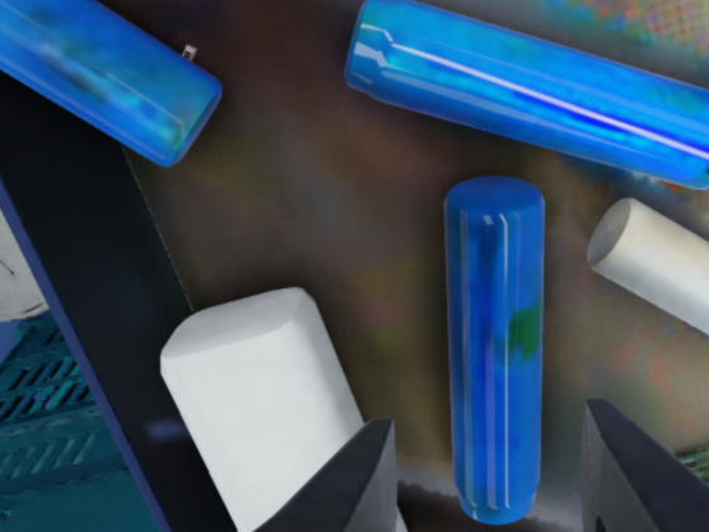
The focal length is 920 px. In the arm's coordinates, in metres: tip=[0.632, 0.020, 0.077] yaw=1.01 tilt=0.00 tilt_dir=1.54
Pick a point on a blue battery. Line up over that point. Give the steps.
Blue battery: at (489, 444)
Going straight down, the gripper lands at: (487, 365)
Offset right in the picture: about 0.000 m
Offset up in the picture: about -0.014 m
Picture right, in the arm's axes = (cos(yaw), sin(yaw)) = (cos(1.01), sin(1.01)) = (0.532, 0.847)
Picture up, in the arm's axes = (-sin(yaw), cos(yaw)) = (-0.847, 0.532)
Move = offset right * picture right + offset up * picture up = 0.000 * (0.532, 0.847) + (-0.014) * (-0.847, 0.532) = (0.012, -0.007) m
Goal = tip + move = (0.632, 0.020) + (0.012, -0.007) = (0.644, 0.013) m
Length of the move = sqrt(0.012^2 + (-0.007)^2) = 0.014 m
Lined up to begin with (within 0.02 m)? 0.014 < 0.02, so yes
